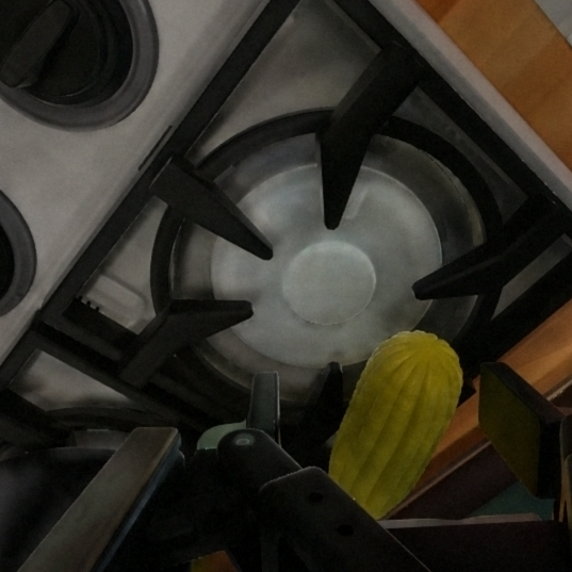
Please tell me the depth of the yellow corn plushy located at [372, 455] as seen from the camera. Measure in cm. 16.2
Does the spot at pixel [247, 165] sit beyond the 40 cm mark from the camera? no
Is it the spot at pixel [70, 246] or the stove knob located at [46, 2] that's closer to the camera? stove knob located at [46, 2]
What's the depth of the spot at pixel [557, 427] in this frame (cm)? 12.3
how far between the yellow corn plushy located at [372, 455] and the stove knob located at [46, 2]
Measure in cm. 14.9
